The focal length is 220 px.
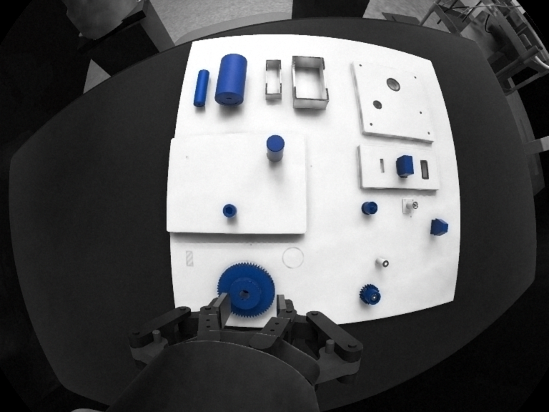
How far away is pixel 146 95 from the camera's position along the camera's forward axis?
0.247m

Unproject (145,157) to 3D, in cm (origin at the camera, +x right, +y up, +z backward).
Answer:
(-16.5, 6.3, -24.3)

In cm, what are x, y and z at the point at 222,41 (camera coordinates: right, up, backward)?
(-7.4, 23.4, -24.5)

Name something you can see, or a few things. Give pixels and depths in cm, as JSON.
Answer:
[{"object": "large blue cylinder", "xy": [234, 71], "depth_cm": 20.9}, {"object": "thin blue cylinder", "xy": [204, 85], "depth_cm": 22.8}, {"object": "small blue gear", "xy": [370, 288], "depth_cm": 21.8}]

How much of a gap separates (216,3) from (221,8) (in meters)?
0.108

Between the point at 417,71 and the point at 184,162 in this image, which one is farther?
the point at 417,71

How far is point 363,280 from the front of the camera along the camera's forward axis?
9.02 inches

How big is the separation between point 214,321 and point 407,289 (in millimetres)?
235

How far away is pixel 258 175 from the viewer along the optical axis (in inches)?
8.71

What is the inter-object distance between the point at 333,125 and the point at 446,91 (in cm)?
23.5

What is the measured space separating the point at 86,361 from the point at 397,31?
823mm

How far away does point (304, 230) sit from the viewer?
0.218m

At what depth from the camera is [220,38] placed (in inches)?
9.64

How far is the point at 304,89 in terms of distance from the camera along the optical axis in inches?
9.44

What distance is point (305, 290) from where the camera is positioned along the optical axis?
0.751ft

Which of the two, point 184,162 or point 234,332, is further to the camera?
point 184,162

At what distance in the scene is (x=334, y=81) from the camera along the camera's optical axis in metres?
0.241

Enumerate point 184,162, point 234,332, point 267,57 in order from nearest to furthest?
point 234,332, point 184,162, point 267,57
